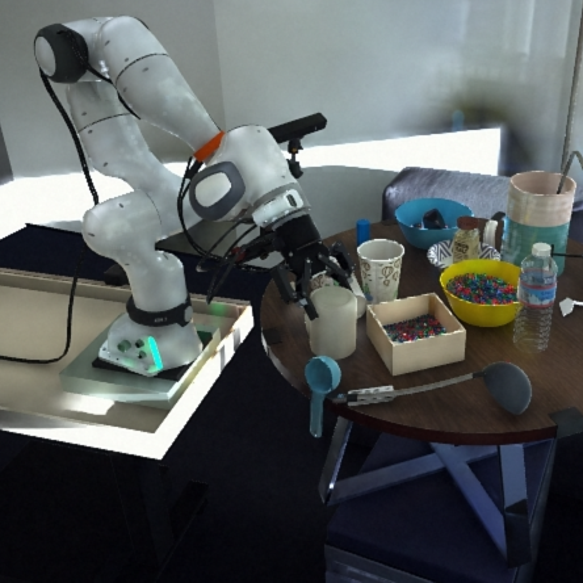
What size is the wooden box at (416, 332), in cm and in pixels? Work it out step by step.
True size ≈ 16.2 cm
Edges: (371, 342), (461, 324)
Size in the image = √((461 − 371)² + (342 − 324)²) = 92 px
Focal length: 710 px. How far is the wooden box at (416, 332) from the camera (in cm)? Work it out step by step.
Depth = focal length × true size ÷ size in the image = 710 × 16.2 ÷ 92 = 125.0 cm
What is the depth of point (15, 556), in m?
1.853
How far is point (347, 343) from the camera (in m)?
1.196
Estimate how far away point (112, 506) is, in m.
1.997
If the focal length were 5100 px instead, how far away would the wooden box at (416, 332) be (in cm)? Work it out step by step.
Depth = focal length × true size ÷ size in the image = 5100 × 16.2 ÷ 92 = 898.0 cm
